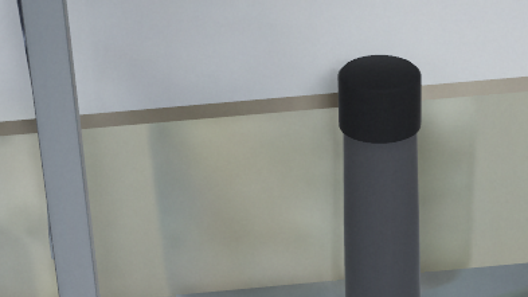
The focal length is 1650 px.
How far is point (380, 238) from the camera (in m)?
1.539
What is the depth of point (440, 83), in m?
1.592
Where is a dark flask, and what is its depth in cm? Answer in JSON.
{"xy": [364, 121], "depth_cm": 147.6}
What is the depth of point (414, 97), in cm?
148.0
